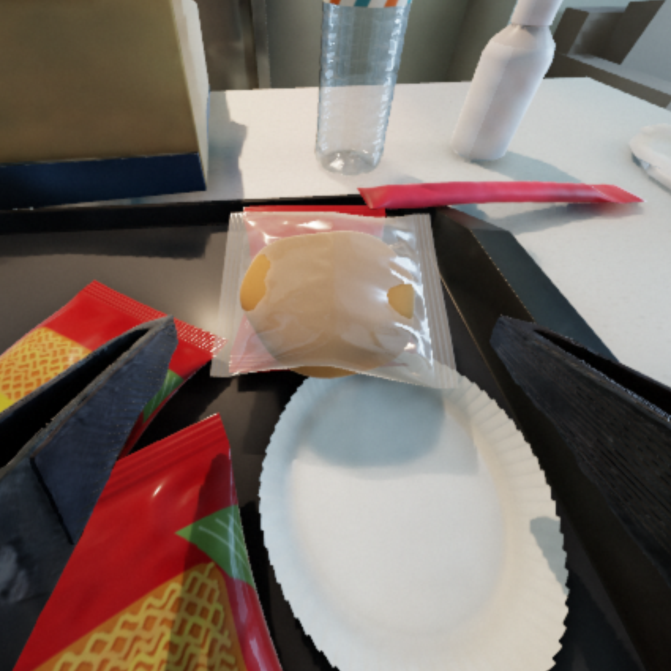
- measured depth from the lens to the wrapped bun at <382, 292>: 0.125 m
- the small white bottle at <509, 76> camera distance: 0.229 m
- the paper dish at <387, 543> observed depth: 0.138 m
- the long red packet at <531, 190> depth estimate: 0.231 m
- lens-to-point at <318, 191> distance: 0.251 m
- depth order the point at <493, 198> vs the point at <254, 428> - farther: the point at <493, 198>
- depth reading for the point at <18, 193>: 0.195 m
